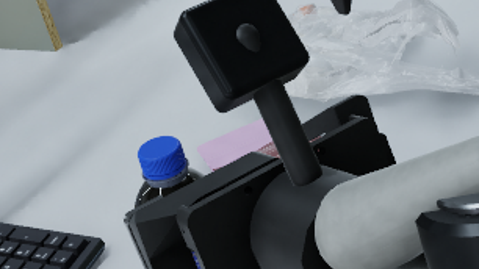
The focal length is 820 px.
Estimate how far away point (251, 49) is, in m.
0.329
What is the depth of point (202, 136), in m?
0.859
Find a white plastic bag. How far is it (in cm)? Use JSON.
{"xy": [360, 46], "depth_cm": 87.5}
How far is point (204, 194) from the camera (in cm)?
36.2
